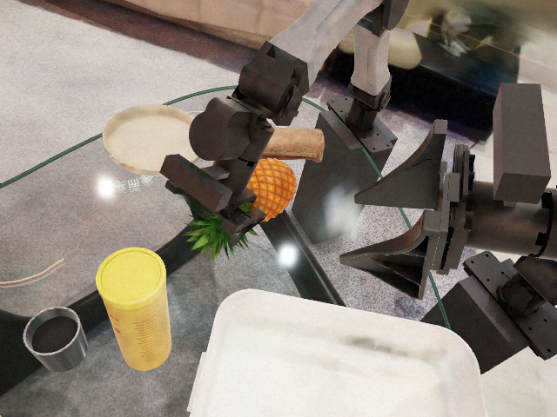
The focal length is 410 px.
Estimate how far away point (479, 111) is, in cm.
168.2
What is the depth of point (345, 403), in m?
0.561
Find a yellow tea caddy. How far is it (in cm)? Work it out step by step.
Position in the image: (130, 297)
Endpoints: (107, 311), (167, 306)
Apparent size = sqrt((167 - 107)^2 + (311 - 306)^2) = 60 px
Real size: about 6.5 cm
Depth = focal length * real size / apparent size = 410 * 6.5 / 60 = 44.4 cm
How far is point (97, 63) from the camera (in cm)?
160.3
